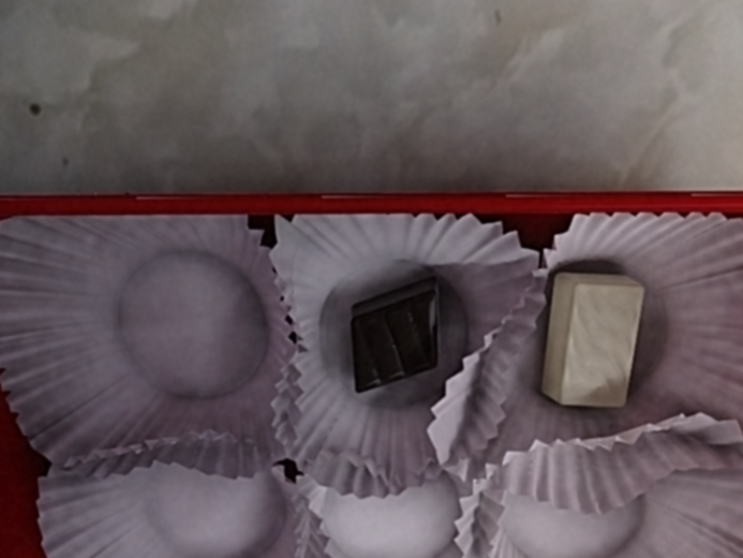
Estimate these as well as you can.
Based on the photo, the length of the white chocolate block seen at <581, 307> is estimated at 35 mm.
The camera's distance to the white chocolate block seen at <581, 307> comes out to 117 mm.
